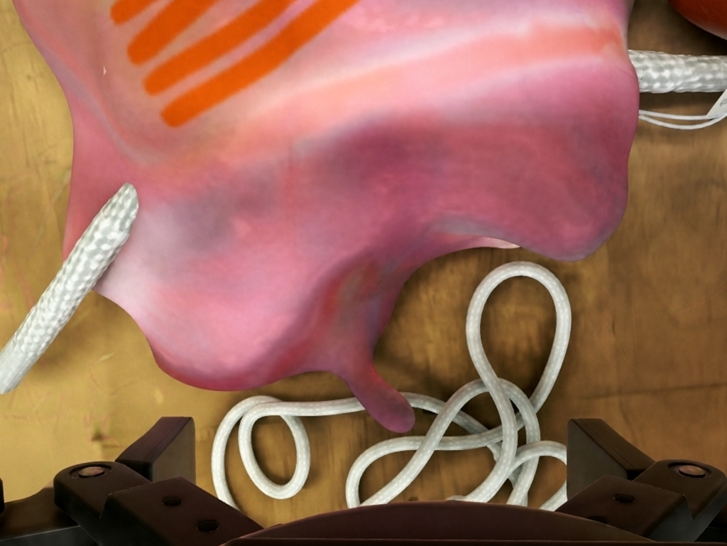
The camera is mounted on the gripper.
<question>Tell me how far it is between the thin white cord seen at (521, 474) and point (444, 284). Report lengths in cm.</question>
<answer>8.4 centimeters</answer>
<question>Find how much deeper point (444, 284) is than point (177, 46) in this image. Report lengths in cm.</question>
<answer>8.4 centimeters</answer>
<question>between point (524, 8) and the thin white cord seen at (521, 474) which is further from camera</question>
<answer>the thin white cord seen at (521, 474)</answer>
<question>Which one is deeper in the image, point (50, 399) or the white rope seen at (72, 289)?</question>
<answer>point (50, 399)</answer>
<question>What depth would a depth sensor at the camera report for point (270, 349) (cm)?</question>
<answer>25.0 centimeters</answer>
